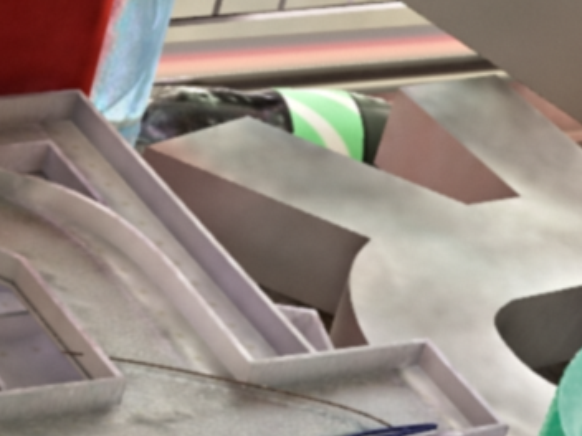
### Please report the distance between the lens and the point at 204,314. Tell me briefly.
The depth of the point at 204,314 is 1.15 meters.

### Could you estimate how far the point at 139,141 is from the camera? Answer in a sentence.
Relative to the camera, the point at 139,141 sits at a depth of 1.49 meters.

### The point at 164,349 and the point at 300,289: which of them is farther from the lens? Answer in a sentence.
As for the point at 164,349 and the point at 300,289, the farther away is the point at 300,289.

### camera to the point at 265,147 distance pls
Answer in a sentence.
The point at 265,147 has a depth from the camera of 1.37 meters.

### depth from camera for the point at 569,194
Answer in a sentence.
Looking through the camera, the point at 569,194 is about 1.41 meters away.

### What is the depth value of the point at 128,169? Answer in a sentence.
From the viewpoint of this photo, the point at 128,169 is 1.27 meters away.

